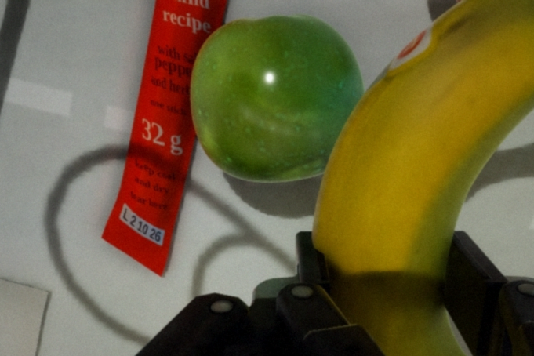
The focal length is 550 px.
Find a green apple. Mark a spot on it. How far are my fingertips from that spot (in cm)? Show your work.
Where the fingertips would meet: at (377, 260), depth ≈ 17.2 cm
Green apple: at (282, 65), depth ≈ 19.0 cm
Forward = object depth - fingertip depth = 19.0 - 17.2 = 1.8 cm
Right of the fingertips ≈ -3.0 cm
Down from the fingertips ≈ -6.7 cm
Total distance = sqrt(forward^2 + right^2 + down^2) = sqrt(1.8^2 + (-3.0)^2 + (-6.7)^2) = 7.6 cm
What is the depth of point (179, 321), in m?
0.113
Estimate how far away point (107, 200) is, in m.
0.276
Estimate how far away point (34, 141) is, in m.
0.263
